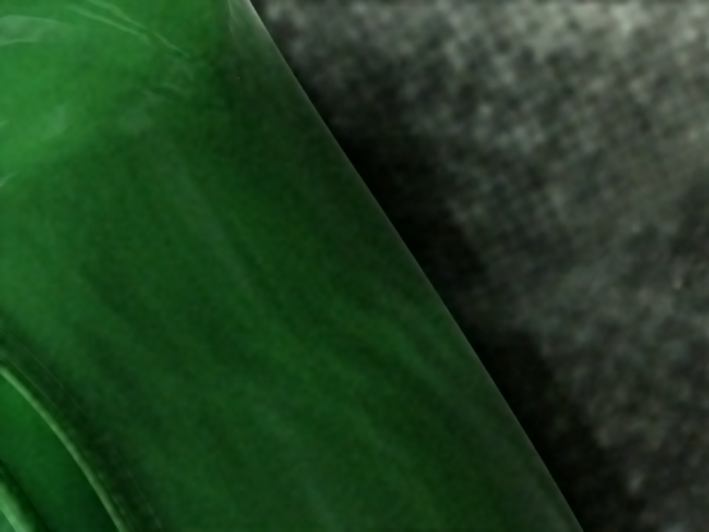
<question>What is the distance between the camera and pixel (605, 515) (m)? Roughly is fine.</question>
<answer>0.06m</answer>
<question>depth of pixel (642, 433)
I need it in m. Roughly is fine.</question>
<answer>0.06m</answer>
<question>What depth would a depth sensor at the camera report for pixel (44, 484) (m)? Roughly is fine.</question>
<answer>0.04m</answer>
